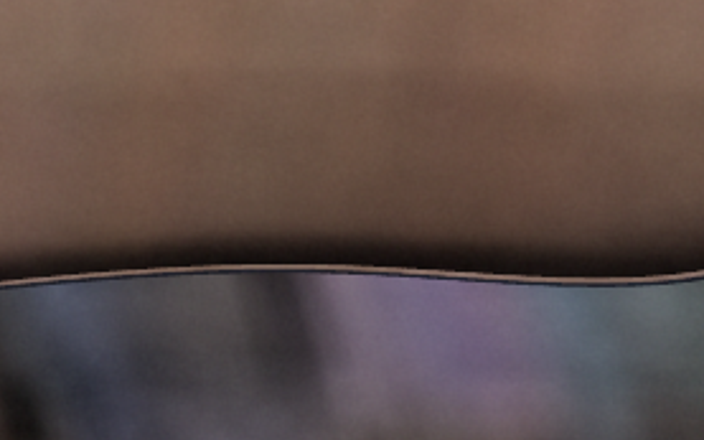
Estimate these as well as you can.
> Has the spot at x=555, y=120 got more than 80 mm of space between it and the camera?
yes
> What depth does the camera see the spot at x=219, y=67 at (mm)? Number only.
164
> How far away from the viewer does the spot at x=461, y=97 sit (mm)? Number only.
165
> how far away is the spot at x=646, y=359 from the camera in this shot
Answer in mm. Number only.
157
